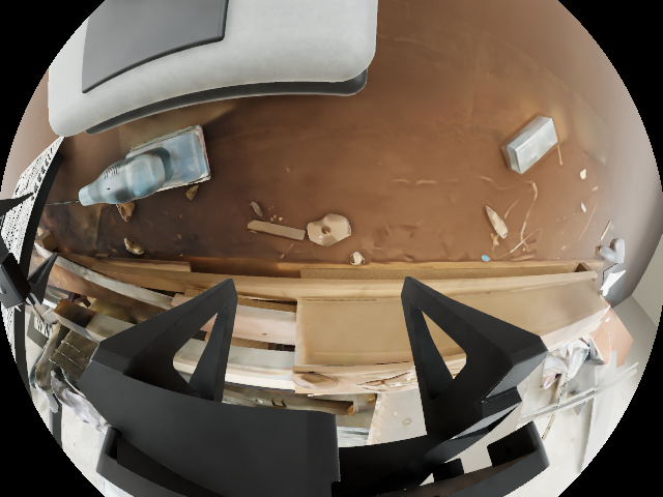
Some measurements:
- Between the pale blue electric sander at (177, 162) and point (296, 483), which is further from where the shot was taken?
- The pale blue electric sander at (177, 162).
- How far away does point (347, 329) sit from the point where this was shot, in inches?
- 14.8 in.
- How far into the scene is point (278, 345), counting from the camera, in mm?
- 612 mm.
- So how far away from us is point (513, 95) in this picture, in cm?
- 29.4 cm.
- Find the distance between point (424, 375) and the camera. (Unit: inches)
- 3.5 in.
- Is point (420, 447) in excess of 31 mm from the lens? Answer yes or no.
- Yes.
